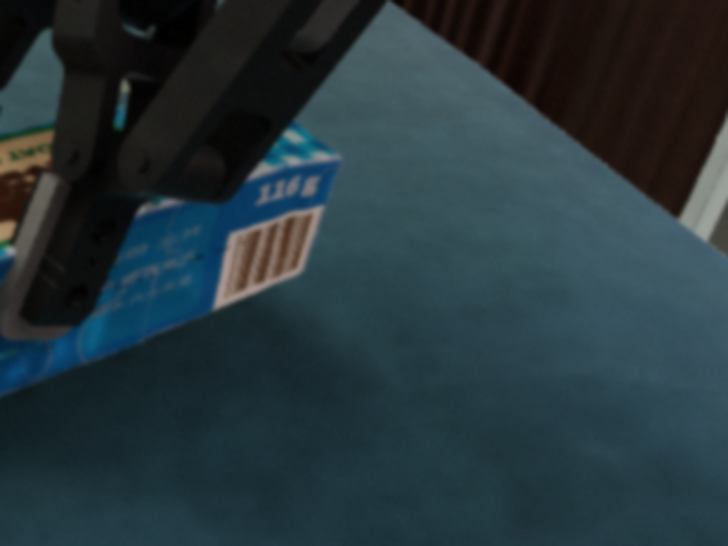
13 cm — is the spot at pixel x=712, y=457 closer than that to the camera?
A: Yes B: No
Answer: B
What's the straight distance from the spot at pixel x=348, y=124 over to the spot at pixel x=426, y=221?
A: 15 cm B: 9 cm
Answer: B
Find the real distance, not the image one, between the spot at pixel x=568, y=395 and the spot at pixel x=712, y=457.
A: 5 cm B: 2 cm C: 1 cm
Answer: A
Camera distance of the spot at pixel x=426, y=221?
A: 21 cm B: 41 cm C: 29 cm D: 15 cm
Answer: B
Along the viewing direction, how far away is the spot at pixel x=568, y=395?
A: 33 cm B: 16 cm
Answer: A
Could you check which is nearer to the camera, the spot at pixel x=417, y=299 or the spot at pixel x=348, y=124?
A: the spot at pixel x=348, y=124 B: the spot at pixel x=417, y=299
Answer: B
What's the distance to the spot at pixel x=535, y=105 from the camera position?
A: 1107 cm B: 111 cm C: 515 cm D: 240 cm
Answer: B
